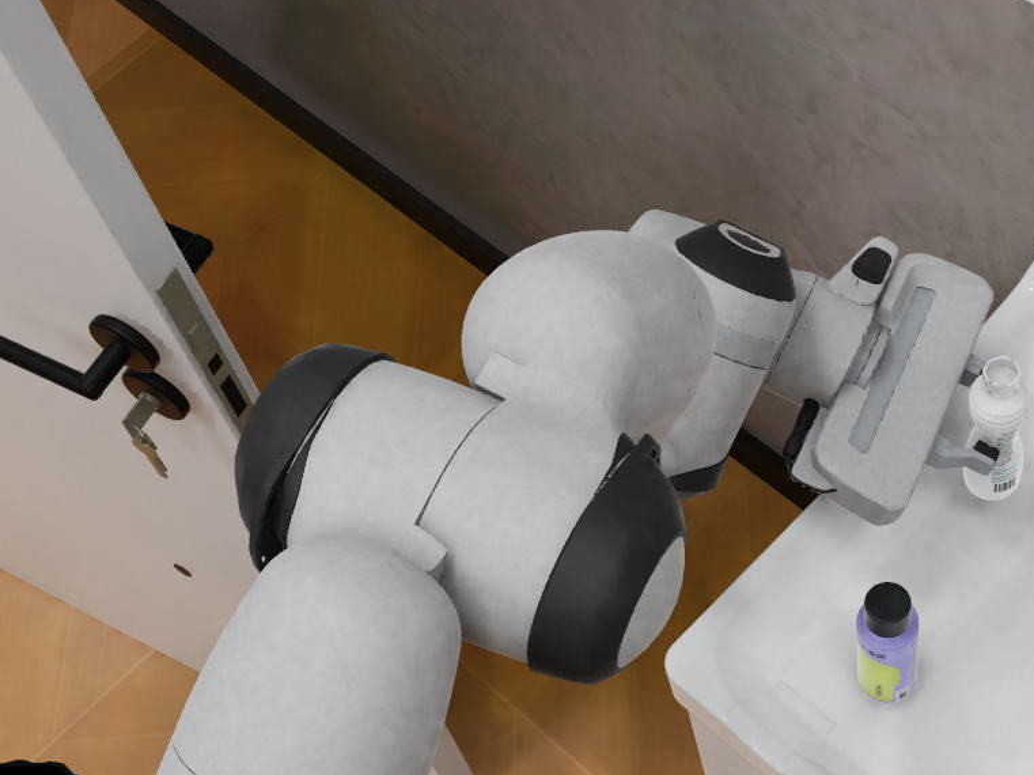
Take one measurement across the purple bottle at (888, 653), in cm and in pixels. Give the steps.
Actual size ~ 4.1 cm
Opposite edges: (857, 653), (918, 653)
Apparent size = 918 - 857 = 61 px
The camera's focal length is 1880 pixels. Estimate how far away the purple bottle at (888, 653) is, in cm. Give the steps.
Depth = focal length * actual size / apparent size = 1880 * 4.1 / 61 = 126.4 cm
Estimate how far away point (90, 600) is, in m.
2.26
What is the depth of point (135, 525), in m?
1.84
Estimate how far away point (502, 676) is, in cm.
223.9
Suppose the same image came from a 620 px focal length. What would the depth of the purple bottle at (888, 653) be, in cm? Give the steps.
Depth = focal length * actual size / apparent size = 620 * 4.1 / 61 = 41.7 cm
